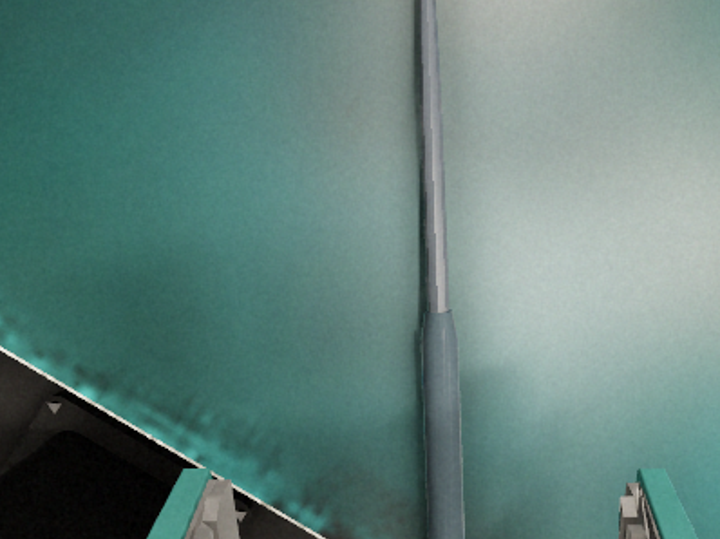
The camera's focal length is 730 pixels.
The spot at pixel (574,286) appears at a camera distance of 5.9 inches.
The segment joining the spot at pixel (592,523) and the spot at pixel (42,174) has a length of 5.3 inches.
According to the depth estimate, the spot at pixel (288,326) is 6.1 inches from the camera.
